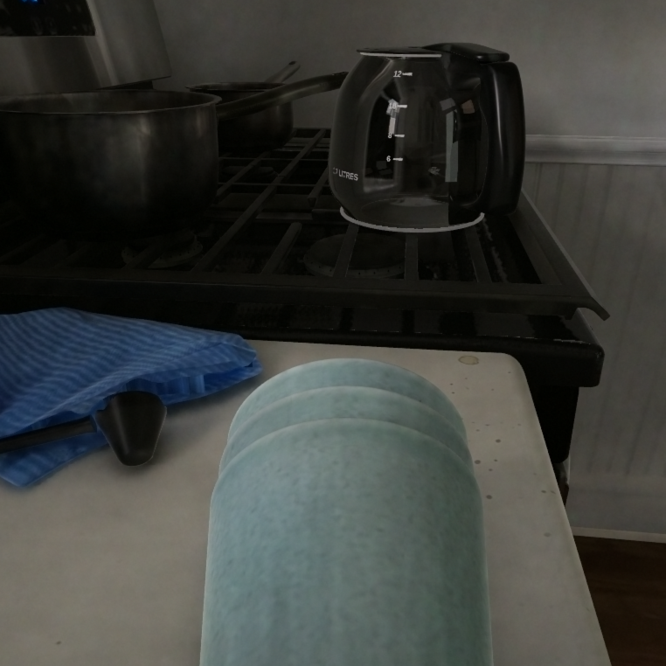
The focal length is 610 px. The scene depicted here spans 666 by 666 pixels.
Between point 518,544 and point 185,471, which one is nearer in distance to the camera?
point 518,544

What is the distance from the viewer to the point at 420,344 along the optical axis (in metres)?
0.421

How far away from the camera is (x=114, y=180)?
0.473m

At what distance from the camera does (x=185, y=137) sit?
19.44 inches

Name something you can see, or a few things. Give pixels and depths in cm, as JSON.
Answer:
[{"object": "metal pot", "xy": [91, 196], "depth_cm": 47.5}, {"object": "glass coffee carafe", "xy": [403, 156], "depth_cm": 48.4}, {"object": "black coffee scoop", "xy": [137, 429], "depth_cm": 29.0}]

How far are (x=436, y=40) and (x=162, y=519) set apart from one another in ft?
3.469

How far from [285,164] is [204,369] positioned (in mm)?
546

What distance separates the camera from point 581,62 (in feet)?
3.546

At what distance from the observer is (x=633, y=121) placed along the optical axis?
3.638 ft

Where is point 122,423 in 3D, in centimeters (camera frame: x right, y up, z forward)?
(-9.8, -4.3, 29.0)

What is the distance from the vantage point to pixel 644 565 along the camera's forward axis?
142.9 centimetres

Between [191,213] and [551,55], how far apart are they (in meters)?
0.842

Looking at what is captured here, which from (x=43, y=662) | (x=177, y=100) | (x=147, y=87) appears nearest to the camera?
(x=43, y=662)

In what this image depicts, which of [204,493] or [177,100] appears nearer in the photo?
[204,493]

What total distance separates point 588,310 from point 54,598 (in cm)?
122.5

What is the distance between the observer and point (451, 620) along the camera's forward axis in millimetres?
139

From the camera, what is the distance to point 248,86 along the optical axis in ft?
3.138

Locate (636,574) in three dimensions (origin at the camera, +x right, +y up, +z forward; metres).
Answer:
(0.716, -0.570, 1.405)
